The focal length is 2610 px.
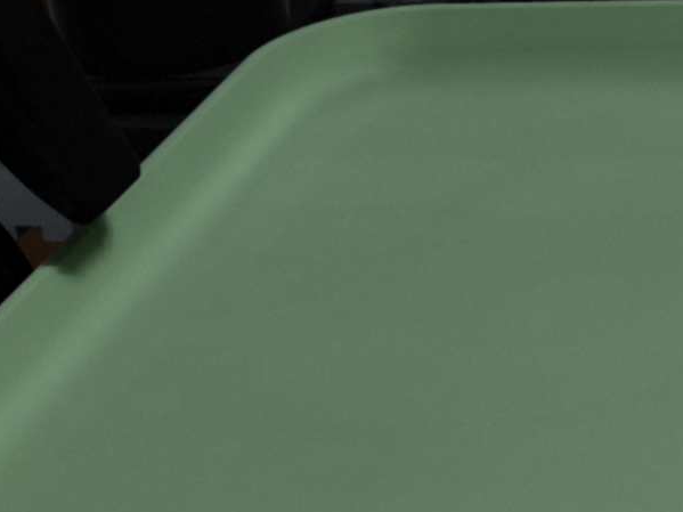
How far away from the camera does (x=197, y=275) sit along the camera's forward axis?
0.490 m

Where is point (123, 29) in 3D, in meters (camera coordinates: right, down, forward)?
(-0.064, -0.067, 0.768)

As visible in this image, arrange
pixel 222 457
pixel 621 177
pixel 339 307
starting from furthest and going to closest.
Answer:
pixel 621 177, pixel 339 307, pixel 222 457

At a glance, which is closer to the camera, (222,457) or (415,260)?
(222,457)

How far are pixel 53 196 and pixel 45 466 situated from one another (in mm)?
54

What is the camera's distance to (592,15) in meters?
0.561

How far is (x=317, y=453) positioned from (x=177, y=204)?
0.104 metres

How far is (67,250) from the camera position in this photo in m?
0.472

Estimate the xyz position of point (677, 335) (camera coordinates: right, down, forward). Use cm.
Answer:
(5.7, 1.3, 44.1)

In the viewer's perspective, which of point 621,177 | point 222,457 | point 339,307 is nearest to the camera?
point 222,457

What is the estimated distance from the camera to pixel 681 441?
0.406 meters

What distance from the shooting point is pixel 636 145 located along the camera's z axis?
0.522 m

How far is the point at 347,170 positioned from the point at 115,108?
0.865ft

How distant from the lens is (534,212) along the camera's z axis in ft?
1.631

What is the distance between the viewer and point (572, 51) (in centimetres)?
56.3

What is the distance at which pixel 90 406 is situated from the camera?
17.47 inches

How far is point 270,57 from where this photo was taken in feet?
1.840

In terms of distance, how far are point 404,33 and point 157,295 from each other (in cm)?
11.8

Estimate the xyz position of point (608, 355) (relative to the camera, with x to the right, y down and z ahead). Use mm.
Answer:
(45, 17, 437)

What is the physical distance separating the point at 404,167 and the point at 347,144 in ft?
0.067

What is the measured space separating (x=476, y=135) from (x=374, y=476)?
144 millimetres

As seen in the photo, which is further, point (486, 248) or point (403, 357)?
point (486, 248)
